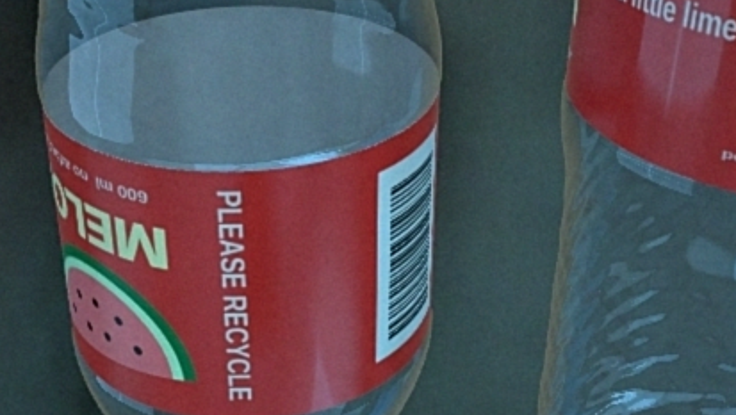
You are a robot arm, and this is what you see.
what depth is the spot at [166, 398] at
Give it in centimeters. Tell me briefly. The distance between the lens and the spot at [166, 398] is 19.2 centimeters.
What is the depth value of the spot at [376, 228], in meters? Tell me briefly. Seen from the camera, the spot at [376, 228] lies at a depth of 0.184 meters.
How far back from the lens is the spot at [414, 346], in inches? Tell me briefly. The spot at [414, 346] sits 8.1 inches from the camera.
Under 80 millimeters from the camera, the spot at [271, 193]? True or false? False.
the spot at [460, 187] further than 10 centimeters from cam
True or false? True.
